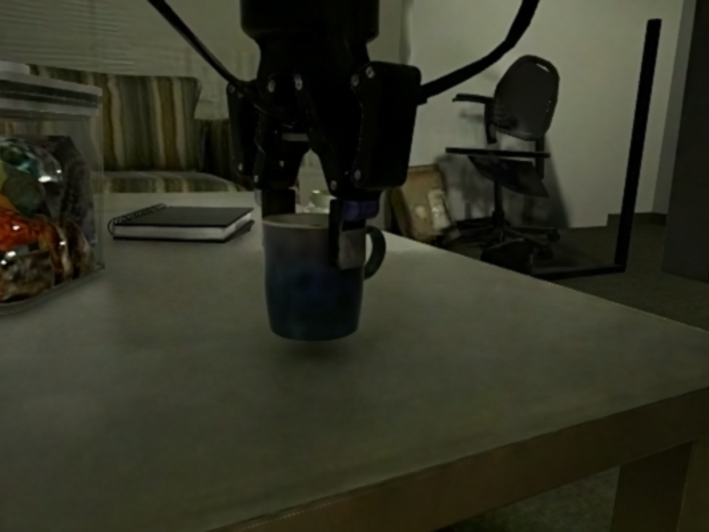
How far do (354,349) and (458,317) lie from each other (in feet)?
0.34

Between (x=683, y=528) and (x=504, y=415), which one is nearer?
(x=504, y=415)

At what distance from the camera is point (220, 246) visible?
2.119 ft

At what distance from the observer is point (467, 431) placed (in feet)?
0.82

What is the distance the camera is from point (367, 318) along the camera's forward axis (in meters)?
0.40

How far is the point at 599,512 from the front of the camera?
89.5 cm

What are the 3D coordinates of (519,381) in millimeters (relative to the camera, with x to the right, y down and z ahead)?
(90, 63, 305)

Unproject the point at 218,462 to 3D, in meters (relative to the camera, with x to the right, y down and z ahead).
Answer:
(-0.053, 0.077, 0.220)

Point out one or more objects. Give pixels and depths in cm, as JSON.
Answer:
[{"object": "black book", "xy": [182, 218], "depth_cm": 70.2}, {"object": "mug", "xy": [307, 315], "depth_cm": 31.0}]

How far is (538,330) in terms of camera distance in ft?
1.28

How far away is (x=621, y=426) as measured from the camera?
275 millimetres

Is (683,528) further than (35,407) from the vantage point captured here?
Yes

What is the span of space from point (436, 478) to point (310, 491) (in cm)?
5.3

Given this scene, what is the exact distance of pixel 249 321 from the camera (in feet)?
1.28

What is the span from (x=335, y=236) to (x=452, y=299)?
7.60 inches

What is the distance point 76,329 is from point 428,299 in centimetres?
25.9

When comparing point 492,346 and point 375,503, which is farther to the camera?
point 492,346

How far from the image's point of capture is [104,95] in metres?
1.88
